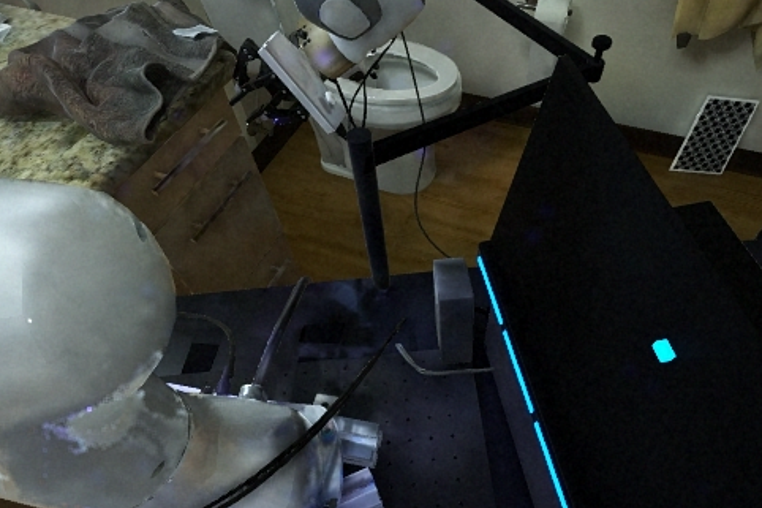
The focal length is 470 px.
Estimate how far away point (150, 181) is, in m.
0.77
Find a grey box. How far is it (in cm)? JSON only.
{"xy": [459, 315], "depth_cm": 53.6}
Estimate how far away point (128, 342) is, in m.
0.19
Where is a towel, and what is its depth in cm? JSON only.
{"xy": [130, 87], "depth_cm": 69.5}
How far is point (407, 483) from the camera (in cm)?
52.5
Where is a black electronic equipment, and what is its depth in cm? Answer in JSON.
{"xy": [690, 383], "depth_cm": 26.4}
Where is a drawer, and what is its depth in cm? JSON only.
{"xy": [241, 204], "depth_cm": 100.4}
